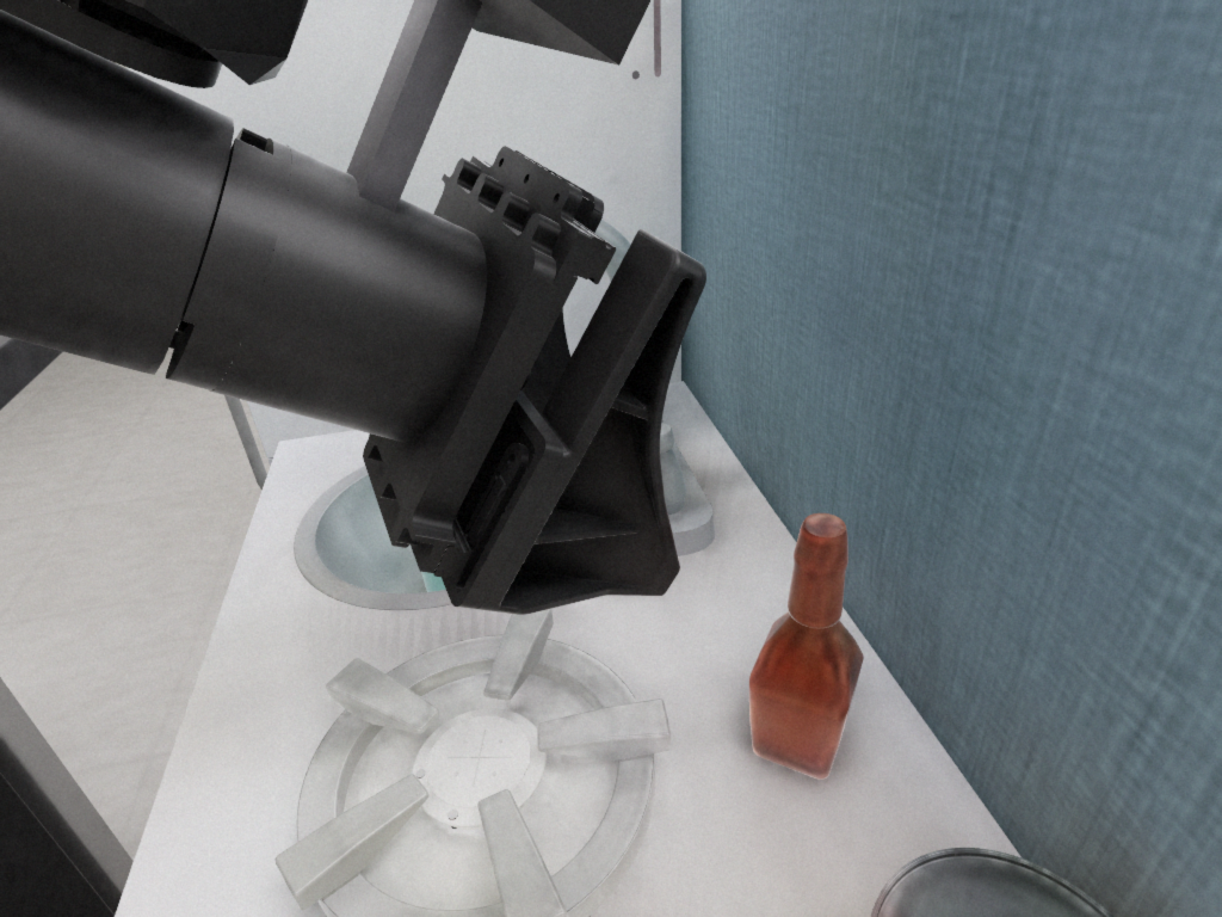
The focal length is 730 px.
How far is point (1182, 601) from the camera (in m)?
0.17
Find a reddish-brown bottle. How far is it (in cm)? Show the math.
Pixel: (821, 654)
Opposite edges: (769, 630), (863, 658)
Size in pixels = √((863 - 769)² + (658 - 630)²) = 98 px
Real size ≈ 3.5 cm
Distance = focal length · real size / size in pixels = 730 · 3.5 / 98 = 26.1 cm
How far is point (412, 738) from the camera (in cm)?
28.8
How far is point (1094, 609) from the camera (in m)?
0.19
